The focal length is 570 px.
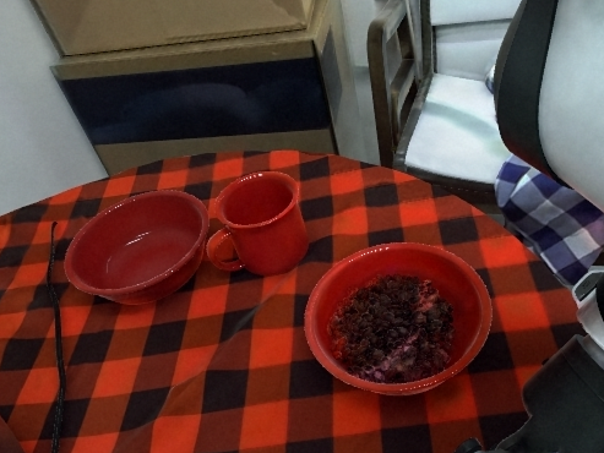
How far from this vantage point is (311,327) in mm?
496

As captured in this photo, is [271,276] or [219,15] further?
[219,15]

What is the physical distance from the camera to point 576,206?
0.865m

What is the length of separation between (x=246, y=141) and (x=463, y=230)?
69.4 cm

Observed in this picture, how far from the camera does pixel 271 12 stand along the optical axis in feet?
3.425

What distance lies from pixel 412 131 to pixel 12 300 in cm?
69.9

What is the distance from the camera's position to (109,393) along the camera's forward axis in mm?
563

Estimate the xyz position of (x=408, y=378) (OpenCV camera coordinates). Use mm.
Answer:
(91, 130, 477)

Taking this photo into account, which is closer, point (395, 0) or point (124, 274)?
point (124, 274)

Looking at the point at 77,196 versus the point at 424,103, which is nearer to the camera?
the point at 77,196

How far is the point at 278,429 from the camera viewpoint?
0.492 metres

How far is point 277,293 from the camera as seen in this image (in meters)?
0.595

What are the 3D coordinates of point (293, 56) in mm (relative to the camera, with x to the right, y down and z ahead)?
(-15, -316, 1064)

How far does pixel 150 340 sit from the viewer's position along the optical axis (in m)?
0.601

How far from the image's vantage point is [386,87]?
99.0cm

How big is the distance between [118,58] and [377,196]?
28.05 inches

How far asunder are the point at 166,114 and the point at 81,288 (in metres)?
0.684
